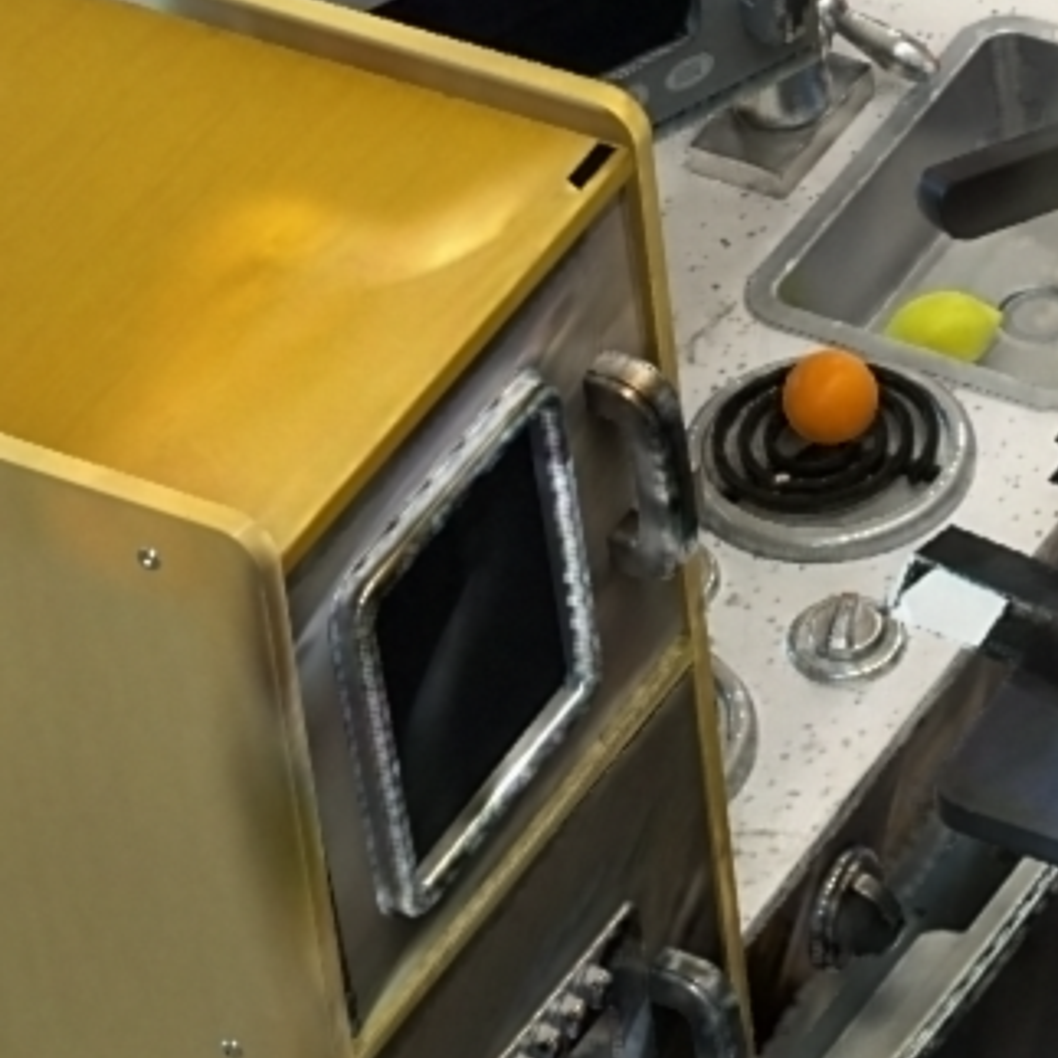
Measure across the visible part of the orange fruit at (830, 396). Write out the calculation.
True size ≈ 4.3 cm
Opposite edges: (830, 350), (830, 445)
Apparent size = 445 − 350 = 95 px
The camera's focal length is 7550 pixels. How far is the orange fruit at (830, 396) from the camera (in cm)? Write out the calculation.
Depth = focal length × true size / apparent size = 7550 × 4.3 / 95 = 341.7 cm
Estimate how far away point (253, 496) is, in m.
2.75
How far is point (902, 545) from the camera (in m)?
3.37
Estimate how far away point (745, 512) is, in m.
3.38
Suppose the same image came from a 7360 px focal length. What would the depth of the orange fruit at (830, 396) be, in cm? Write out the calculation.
Depth = focal length × true size / apparent size = 7360 × 4.3 / 95 = 333.1 cm
